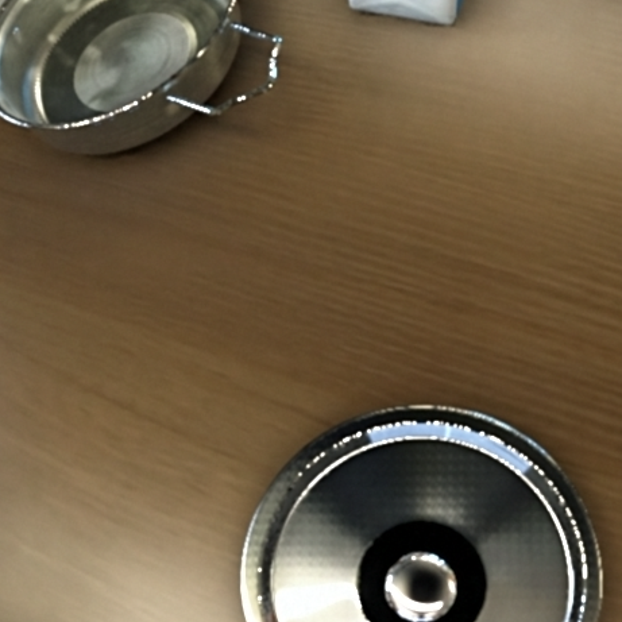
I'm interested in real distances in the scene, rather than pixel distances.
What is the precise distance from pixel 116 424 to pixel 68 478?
23 millimetres

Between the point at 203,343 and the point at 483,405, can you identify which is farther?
the point at 203,343

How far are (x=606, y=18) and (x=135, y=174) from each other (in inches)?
7.00

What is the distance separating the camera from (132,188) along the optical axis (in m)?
0.229

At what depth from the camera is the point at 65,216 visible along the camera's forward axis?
23.0cm

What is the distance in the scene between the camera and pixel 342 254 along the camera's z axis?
0.682 ft

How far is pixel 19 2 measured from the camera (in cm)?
23.7

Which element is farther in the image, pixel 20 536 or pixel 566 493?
pixel 20 536

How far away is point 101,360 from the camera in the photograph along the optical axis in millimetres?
211

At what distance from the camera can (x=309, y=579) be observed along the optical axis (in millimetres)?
178

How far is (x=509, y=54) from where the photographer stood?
0.222 metres

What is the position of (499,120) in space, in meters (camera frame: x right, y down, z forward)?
(0.060, -0.063, 0.214)

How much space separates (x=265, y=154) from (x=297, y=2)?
2.71 inches

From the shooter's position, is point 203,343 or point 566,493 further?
point 203,343

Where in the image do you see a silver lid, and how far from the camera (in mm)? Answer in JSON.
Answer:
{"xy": [470, 555], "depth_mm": 170}

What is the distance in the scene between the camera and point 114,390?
0.207 m

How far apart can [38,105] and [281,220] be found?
115 millimetres

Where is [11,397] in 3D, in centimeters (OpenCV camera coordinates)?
(-9.9, 2.7, 21.3)
